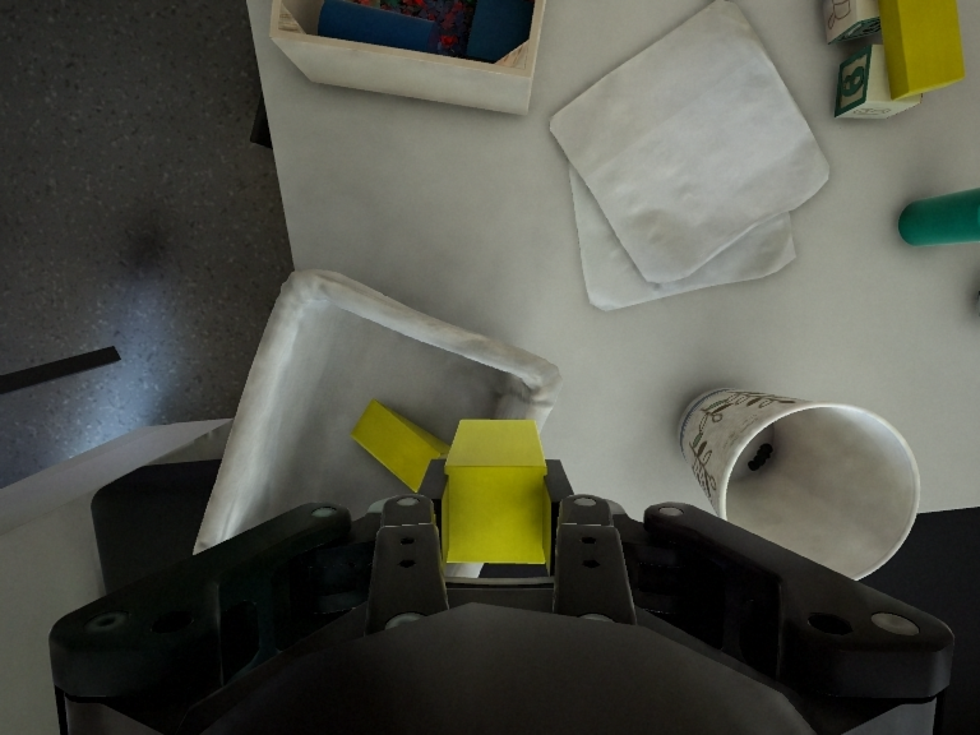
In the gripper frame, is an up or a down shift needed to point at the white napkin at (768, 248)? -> up
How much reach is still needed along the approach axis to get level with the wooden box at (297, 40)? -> approx. 12.7 centimeters
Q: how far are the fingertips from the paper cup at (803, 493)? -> approx. 22.6 centimeters
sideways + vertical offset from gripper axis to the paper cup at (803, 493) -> right: 17.5 centimeters, down: 5.0 centimeters
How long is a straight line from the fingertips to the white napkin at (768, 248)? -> approx. 26.2 centimeters
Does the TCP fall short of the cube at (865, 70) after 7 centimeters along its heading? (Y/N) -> Y
